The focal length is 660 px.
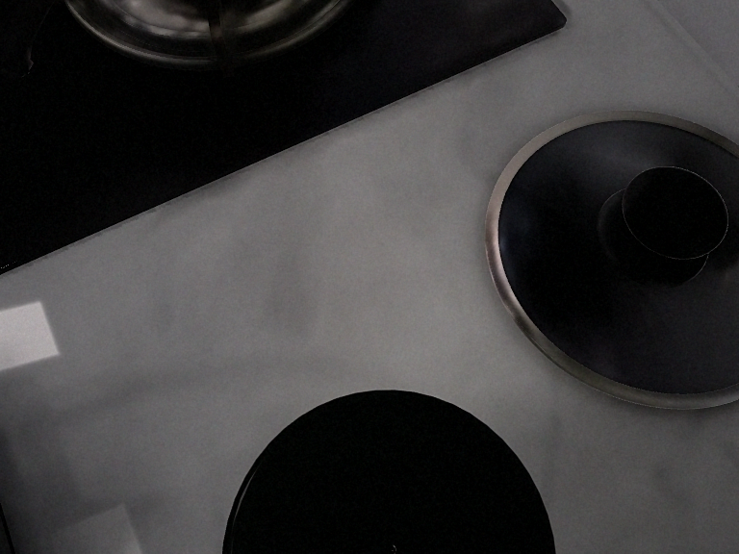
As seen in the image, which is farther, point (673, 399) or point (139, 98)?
point (139, 98)

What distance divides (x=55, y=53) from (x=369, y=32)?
0.707 ft

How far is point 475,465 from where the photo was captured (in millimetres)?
62

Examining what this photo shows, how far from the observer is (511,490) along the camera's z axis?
0.201 ft

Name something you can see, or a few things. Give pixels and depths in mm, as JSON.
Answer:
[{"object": "stove burner", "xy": [124, 48], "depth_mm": 440}]

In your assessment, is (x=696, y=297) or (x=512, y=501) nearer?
(x=512, y=501)

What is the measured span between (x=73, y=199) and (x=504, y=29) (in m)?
0.307

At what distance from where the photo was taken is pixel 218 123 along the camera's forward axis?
1.396 feet

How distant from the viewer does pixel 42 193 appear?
405 millimetres

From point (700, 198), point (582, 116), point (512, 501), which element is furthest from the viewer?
point (582, 116)

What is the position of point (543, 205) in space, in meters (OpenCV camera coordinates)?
(0.103, -0.043, 0.391)

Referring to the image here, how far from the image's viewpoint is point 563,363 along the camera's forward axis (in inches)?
14.08

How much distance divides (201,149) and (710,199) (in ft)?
0.978

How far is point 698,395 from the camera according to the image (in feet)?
1.150

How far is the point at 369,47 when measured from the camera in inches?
17.72

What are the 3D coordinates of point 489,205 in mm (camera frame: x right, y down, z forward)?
(72, -43, 396)

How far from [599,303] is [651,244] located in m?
0.044

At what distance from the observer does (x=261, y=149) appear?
0.418 m
